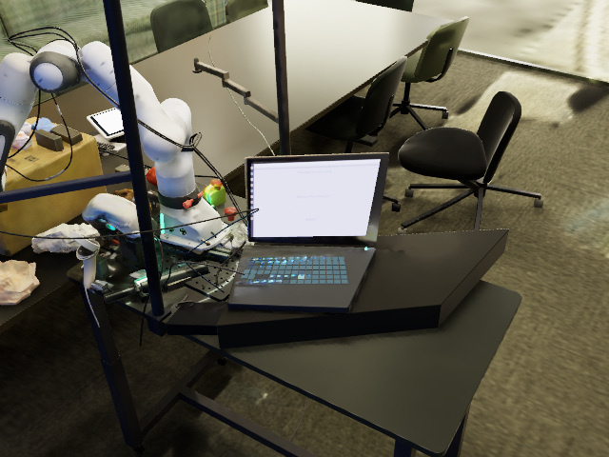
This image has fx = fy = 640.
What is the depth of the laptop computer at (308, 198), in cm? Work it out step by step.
True span ≈ 37.2 cm
Endpoints: (246, 198), (382, 198)
Apparent span = 382 - 246 = 136 px
Depth = focal length * true span / apparent span = 640 * 37.2 / 136 = 175.1 cm
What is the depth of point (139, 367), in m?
2.788
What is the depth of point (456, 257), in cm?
181.9
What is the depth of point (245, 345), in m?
1.662
